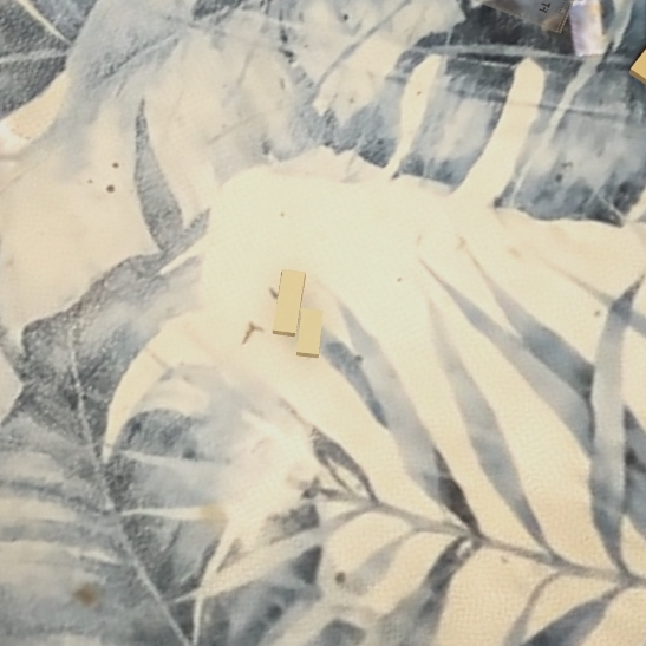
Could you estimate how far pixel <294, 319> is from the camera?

0.858 m.

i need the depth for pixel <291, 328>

0.858 m.

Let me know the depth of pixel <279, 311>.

0.859 m.

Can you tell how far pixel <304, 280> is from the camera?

0.863 m.

